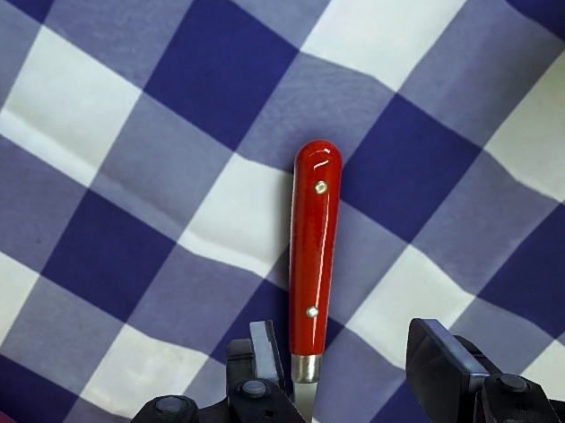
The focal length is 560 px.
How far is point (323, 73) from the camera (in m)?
0.20
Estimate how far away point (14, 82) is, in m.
0.20
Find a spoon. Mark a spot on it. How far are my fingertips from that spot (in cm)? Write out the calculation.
Where the fingertips would meet: pixel (337, 346), depth ≈ 16.8 cm
Spoon: pixel (314, 228), depth ≈ 21.2 cm
Forward = object depth - fingertip depth = 21.2 - 16.8 = 4.4 cm
Right of the fingertips ≈ 0.1 cm
Down from the fingertips ≈ -4.0 cm
Straight-line distance = √(forward² + right² + down²) = √(4.4² + 0.1² + (-4.0)²) = 5.9 cm
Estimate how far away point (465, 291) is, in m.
0.23
